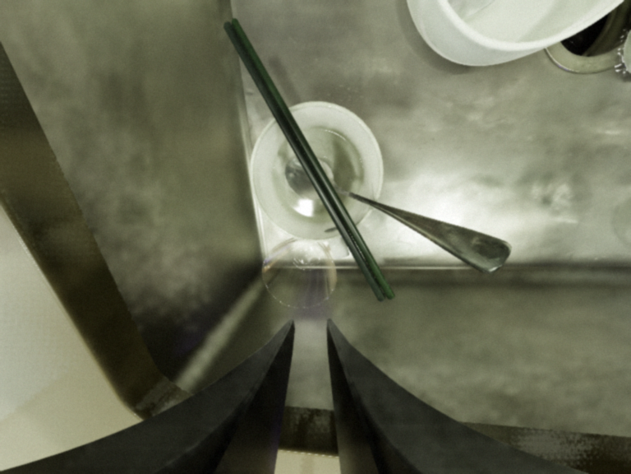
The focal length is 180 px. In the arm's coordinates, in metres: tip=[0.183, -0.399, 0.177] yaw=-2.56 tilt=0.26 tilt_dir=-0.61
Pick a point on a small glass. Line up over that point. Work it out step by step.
Small glass: pixel (283, 269)
Spot straight below the gripper: (322, 247)
Offset right in the picture ≈ -0.046 m
Offset up in the picture ≈ -0.023 m
Picture right, in the arm's axes = (cos(yaw), sin(yaw)) = (cos(-2.56), sin(-2.56)) = (-0.836, -0.549)
Picture up, in the arm's axes = (-sin(yaw), cos(yaw)) = (0.549, -0.836)
Move = offset right × picture right + offset up × picture up = -0.046 × (-0.836, -0.549) + (-0.023) × (0.549, -0.836) = (0.026, 0.044) m
Target = tip + move = (0.183, -0.399) + (0.026, 0.044) = (0.209, -0.355) m
Distance to move = √(0.026² + 0.044²) = 0.051 m
Lined up to begin with (within 0.02 m)? 0.051 ≥ 0.02, so no
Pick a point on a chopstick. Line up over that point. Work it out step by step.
Chopstick: pixel (231, 31)
Spot straight below the gripper: (322, 247)
Offset right in the picture ≈ -0.056 m
Offset up in the picture ≈ 0.173 m
Picture right, in the arm's axes = (cos(yaw), sin(yaw)) = (cos(-2.56), sin(-2.56)) = (-0.836, -0.549)
Picture up, in the arm's axes = (-sin(yaw), cos(yaw)) = (0.549, -0.836)
Move = offset right × picture right + offset up × picture up = -0.056 × (-0.836, -0.549) + 0.173 × (0.549, -0.836) = (0.142, -0.114) m
Target = tip + move = (0.183, -0.399) + (0.142, -0.114) = (0.325, -0.513) m
Distance to move = √(0.142² + (-0.114)²) = 0.182 m
Lined up to begin with (within 0.02 m)? 0.182 ≥ 0.02, so no
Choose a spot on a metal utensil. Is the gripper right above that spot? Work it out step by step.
Metal utensil: pixel (483, 256)
Spot straight below the gripper: (322, 247)
Offset right in the picture ≈ 0.102 m
Offset up in the picture ≈ 0.042 m (measured in the arm's xy plane; from this camera angle, the point appears below the landing spot)
Picture right, in the arm's axes = (cos(yaw), sin(yaw)) = (cos(-2.56), sin(-2.56)) = (-0.836, -0.549)
Picture up, in the arm's axes = (-sin(yaw), cos(yaw)) = (0.549, -0.836)
Move = offset right × picture right + offset up × picture up = 0.102 × (-0.836, -0.549) + 0.042 × (0.549, -0.836) = (-0.062, -0.091) m
Target = tip + move = (0.183, -0.399) + (-0.062, -0.091) = (0.121, -0.490) m
Distance to move = √((-0.062)² + (-0.091)²) = 0.110 m
Lined up (within 0.02 m)? 0.110 ≥ 0.02, so no
